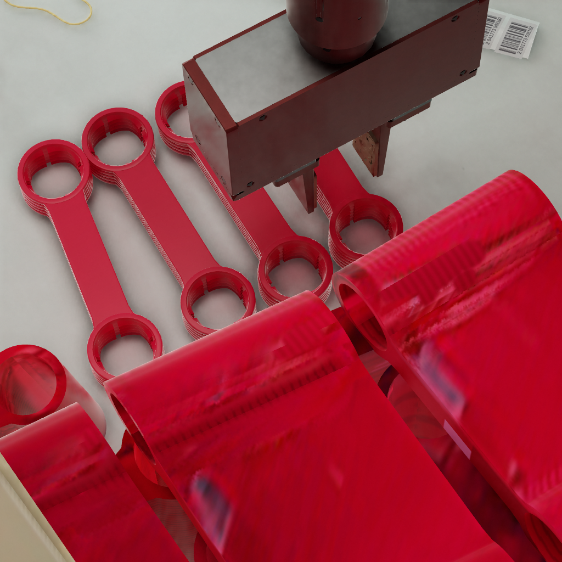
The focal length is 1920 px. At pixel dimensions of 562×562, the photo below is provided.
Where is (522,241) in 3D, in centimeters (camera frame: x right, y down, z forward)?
(9.1, -1.5, 72.4)

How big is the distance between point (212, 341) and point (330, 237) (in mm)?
320

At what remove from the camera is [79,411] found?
70.5cm

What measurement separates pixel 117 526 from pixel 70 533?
0.68 inches

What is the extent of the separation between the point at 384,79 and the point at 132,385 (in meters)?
0.27

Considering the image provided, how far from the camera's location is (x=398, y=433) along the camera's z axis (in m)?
0.70

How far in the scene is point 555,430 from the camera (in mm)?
699

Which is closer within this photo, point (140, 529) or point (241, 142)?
point (140, 529)

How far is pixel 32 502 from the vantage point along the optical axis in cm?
45.6

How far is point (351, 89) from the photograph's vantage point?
0.90 metres

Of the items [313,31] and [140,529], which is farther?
[313,31]

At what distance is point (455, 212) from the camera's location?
729 mm

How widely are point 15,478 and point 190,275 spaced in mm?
561

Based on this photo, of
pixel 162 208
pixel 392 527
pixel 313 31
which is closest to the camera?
pixel 392 527

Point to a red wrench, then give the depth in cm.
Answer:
(348, 186), 103.3 cm

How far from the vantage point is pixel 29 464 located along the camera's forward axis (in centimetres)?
69.4

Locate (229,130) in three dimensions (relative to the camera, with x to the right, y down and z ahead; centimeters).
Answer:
(-2.4, -6.8, 87.3)

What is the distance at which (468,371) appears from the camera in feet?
2.33
